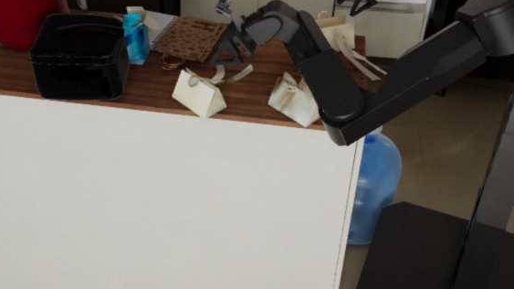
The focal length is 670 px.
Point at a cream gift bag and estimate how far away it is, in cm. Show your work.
Location: (285, 94)
Opposite edges: (287, 116), (304, 88)
Size in the image = √((304 - 287)² + (116 - 88)²) = 33 px
Actual size ≈ 8.4 cm
Depth = focal length × actual size / size in the image = 670 × 8.4 / 33 = 170.5 cm
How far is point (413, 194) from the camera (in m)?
2.690
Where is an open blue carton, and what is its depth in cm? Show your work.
Location: (136, 37)
Opposite edges: (141, 6), (141, 59)
Size in the image = 59 - 6 = 53 px
Actual size ≈ 14.7 cm
Depth = focal length × actual size / size in the image = 670 × 14.7 / 53 = 185.8 cm
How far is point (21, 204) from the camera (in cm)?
199.2
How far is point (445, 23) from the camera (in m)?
3.040
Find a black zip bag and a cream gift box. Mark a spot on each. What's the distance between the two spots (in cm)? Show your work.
Black zip bag: at (99, 41), depth ≈ 166.1 cm
Cream gift box: at (189, 92), depth ≈ 168.6 cm
Offset in the image plane ≈ 25.7 cm
Depth offset = 168.6 - 166.1 = 2.5 cm
Total distance = √(offset in the image plane² + depth offset²) = √(25.7² + 2.5²) = 25.8 cm
